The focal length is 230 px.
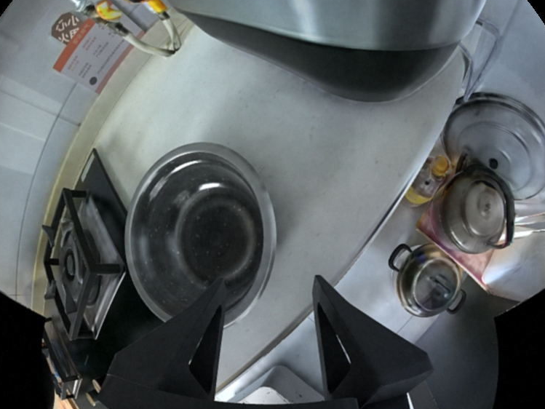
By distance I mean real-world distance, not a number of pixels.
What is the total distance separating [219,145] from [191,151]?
0.032 metres

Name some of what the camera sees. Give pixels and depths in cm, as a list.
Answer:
- steel kettle (444,208): 45.5 cm
- gas stove (73,330): 23.6 cm
- metal cookware (400,262): 76.1 cm
- steel bowl (227,230): 23.9 cm

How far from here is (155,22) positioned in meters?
0.332

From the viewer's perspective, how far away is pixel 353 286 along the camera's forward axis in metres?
0.882

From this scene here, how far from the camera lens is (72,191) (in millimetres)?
308

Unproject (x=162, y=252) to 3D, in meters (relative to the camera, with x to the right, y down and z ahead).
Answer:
(-0.130, 0.057, 0.243)

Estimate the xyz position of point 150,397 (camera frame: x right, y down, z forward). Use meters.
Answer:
(-0.031, 0.050, 0.037)

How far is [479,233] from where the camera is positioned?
1.253 ft

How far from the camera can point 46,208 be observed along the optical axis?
367 mm

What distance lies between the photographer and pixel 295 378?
0.802 meters

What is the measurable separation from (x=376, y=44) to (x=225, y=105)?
0.214 metres

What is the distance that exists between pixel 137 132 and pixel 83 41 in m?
0.243

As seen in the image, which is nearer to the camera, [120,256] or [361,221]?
[361,221]

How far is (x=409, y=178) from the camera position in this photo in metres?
0.190

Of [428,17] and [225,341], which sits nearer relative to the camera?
[428,17]

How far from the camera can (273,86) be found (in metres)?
0.254

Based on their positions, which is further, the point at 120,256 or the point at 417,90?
the point at 120,256

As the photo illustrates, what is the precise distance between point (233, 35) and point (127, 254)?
263mm
